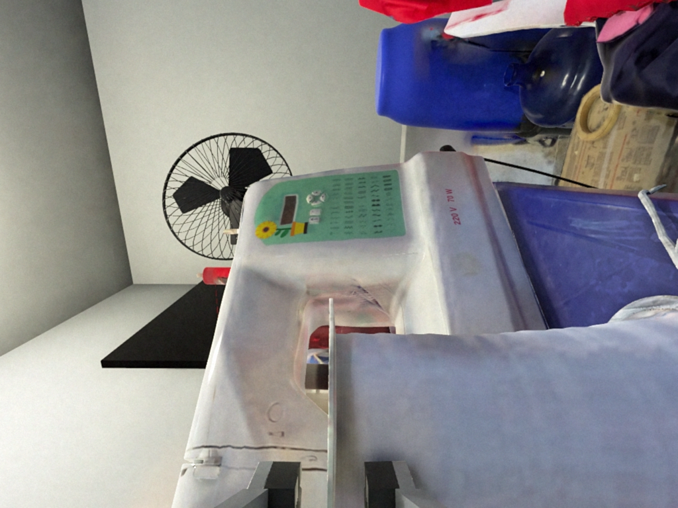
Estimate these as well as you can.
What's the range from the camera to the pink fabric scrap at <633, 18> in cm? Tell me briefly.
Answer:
Roughly 43.2 cm from the viewpoint.
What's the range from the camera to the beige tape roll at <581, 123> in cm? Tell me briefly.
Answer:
Roughly 69.1 cm from the viewpoint.
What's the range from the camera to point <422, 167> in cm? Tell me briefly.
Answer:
Roughly 36.4 cm from the viewpoint.
